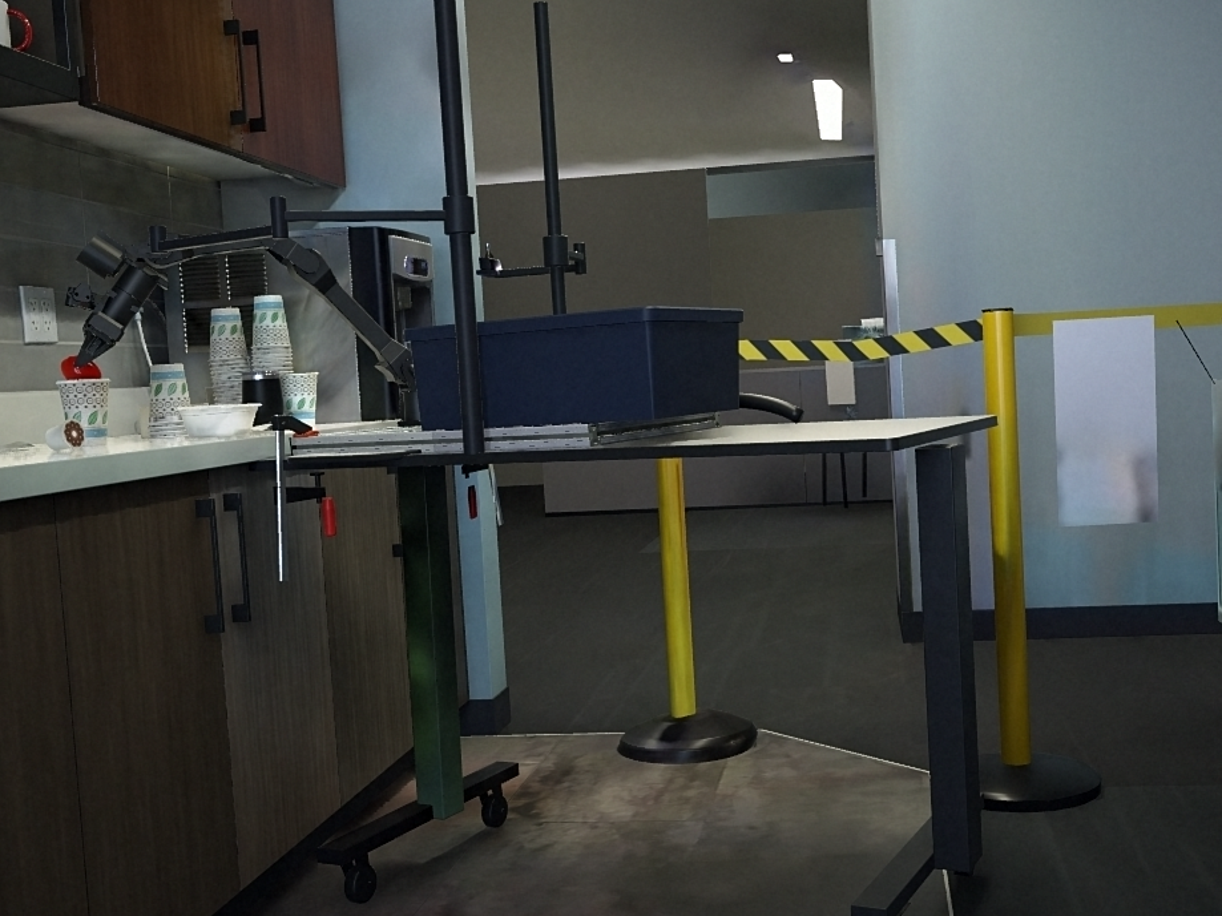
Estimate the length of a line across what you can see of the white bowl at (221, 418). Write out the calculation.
Real size ≈ 12.3 cm
Opposite edges: (183, 422), (253, 419)
Apparent size = √((253 − 183)² + (422 − 419)²) = 70 px
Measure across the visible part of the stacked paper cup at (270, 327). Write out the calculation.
Real size ≈ 11.8 cm
Opposite edges: (269, 295), (271, 348)
Apparent size = √((271 − 269)² + (348 − 295)²) = 53 px
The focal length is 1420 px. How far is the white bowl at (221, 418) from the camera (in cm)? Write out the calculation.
Depth = focal length × real size / apparent size = 1420 × 12.3 / 70 = 249.5 cm
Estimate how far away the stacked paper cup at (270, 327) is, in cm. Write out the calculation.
Depth = focal length × real size / apparent size = 1420 × 11.8 / 53 = 316.2 cm
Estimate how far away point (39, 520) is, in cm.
186.7
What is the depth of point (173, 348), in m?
3.298
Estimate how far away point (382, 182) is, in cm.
369.5
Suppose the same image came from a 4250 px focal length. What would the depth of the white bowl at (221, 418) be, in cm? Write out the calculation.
Depth = focal length × real size / apparent size = 4250 × 12.3 / 70 = 746.8 cm
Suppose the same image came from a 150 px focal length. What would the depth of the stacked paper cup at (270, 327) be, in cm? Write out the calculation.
Depth = focal length × real size / apparent size = 150 × 11.8 / 53 = 33.4 cm
